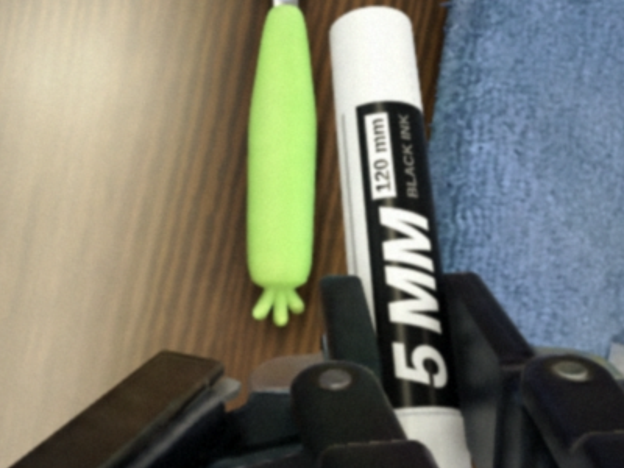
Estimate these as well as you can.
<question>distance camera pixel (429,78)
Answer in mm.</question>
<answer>About 313 mm from the camera.</answer>
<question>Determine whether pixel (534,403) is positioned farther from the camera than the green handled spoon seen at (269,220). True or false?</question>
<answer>false</answer>
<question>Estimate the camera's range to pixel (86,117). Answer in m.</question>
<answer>The camera is 0.305 m from pixel (86,117).</answer>
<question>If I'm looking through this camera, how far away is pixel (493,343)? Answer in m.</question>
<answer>That's 0.139 m.</answer>
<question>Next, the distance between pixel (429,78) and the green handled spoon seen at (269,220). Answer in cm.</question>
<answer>Straight line: 7.5 cm.</answer>
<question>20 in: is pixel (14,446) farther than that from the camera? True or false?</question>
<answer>false</answer>
